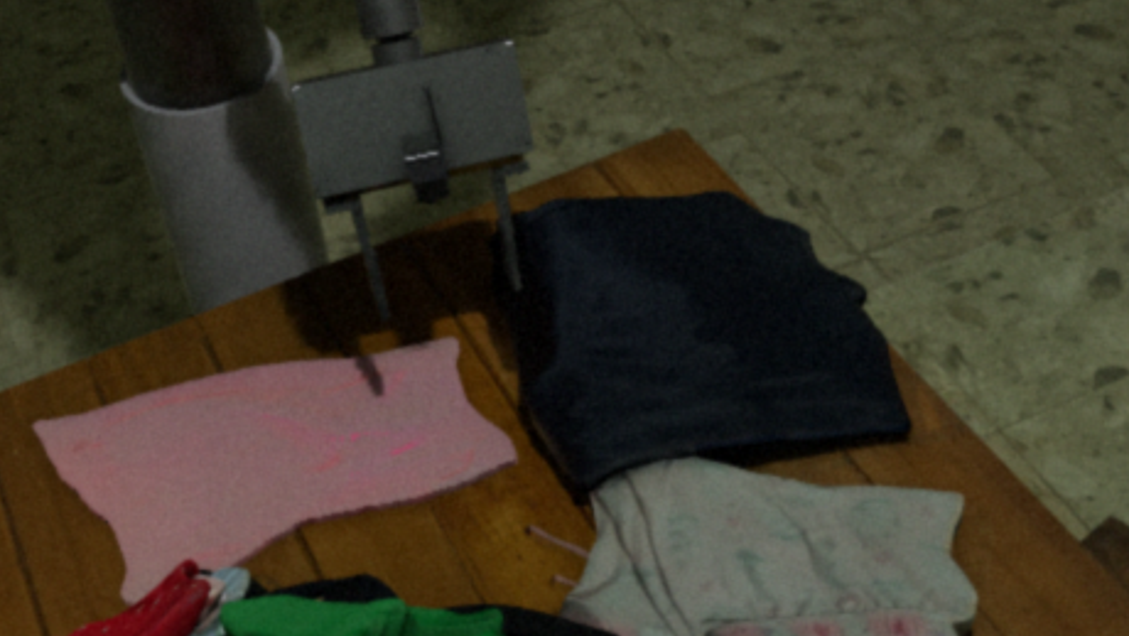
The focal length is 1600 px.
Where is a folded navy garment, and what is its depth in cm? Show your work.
Pixel: (725, 290)
Opposite edges: (513, 357), (866, 291)
Span in the image = sqrt((866 - 513)**2 + (357 - 291)**2) = 359 px
Actual span ~ 28.9 cm
Depth = focal length * actual span / span in the image = 1600 * 28.9 / 359 = 128.8 cm
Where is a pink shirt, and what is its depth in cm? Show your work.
Pixel: (175, 450)
Opposite edges: (91, 510), (459, 380)
Span in the image = sqrt((459 - 91)**2 + (510 - 380)**2) = 390 px
Actual span ~ 30.6 cm
Depth = focal length * actual span / span in the image = 1600 * 30.6 / 390 = 125.5 cm
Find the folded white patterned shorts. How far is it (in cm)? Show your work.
Pixel: (874, 605)
Opposite edges: (562, 546), (976, 602)
Span in the image = sqrt((976 - 562)**2 + (602 - 546)**2) = 418 px
Actual span ~ 29.0 cm
Depth = focal length * actual span / span in the image = 1600 * 29.0 / 418 = 111.0 cm
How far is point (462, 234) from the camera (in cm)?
143.7
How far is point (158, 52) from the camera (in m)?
1.46
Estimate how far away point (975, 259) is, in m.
2.50
